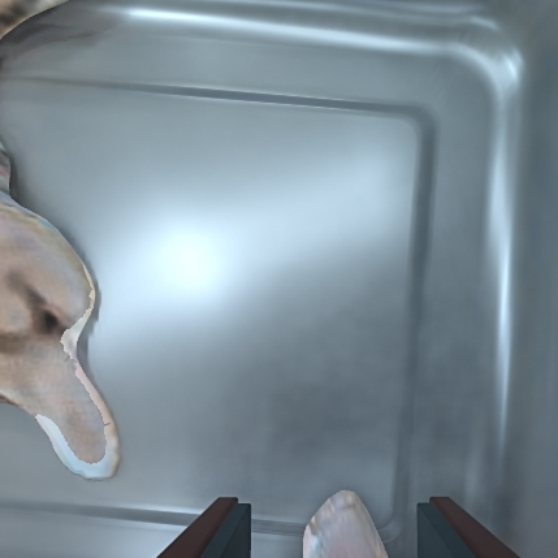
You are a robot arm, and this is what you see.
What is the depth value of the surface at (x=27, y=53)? Its depth is about 12.2 cm.
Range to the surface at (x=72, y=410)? It's roughly 9.1 cm from the lens.
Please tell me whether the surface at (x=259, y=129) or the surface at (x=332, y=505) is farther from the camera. The surface at (x=259, y=129) is farther.
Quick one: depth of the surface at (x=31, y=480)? Roughly 9.0 cm from the viewpoint.
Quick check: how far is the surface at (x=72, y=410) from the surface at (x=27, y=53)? Around 9.7 cm, point to point.
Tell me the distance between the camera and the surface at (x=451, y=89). Roughly 10.3 cm.
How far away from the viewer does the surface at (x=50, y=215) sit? Roughly 10.8 cm from the viewpoint.
